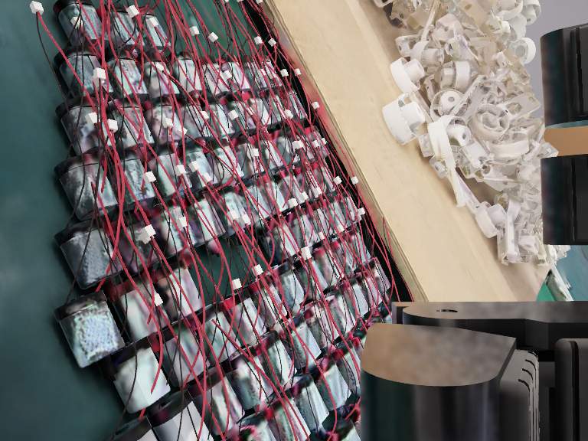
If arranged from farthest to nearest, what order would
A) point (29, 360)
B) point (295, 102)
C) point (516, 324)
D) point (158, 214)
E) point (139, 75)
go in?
point (295, 102) → point (139, 75) → point (158, 214) → point (29, 360) → point (516, 324)

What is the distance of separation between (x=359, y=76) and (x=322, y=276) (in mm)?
233

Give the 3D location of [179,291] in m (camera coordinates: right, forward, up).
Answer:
(-0.044, 0.203, -0.028)

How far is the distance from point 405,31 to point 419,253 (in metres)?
0.389

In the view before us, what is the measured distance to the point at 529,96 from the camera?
580 mm

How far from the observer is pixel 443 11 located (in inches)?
24.46

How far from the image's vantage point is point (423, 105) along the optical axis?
57.9cm

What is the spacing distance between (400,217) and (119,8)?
0.729 feet

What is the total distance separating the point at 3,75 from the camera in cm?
19.7

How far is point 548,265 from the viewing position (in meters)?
0.717

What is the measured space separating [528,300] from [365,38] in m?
0.338

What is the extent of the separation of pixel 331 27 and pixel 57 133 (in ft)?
0.960

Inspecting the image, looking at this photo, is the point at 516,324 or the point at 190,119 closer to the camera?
the point at 516,324

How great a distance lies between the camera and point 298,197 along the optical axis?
293 mm

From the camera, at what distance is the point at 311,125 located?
32.6cm

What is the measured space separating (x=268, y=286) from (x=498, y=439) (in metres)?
0.189

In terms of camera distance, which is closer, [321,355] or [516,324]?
[516,324]

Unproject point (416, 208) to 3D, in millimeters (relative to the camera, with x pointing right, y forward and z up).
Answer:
(98, 417, 9)

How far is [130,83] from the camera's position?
220mm

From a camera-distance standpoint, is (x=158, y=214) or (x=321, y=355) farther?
(x=321, y=355)

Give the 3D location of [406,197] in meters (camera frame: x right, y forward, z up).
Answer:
(0.088, 0.405, 0.018)

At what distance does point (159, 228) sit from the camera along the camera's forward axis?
212mm

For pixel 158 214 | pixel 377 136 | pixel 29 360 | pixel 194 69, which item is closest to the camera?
pixel 29 360
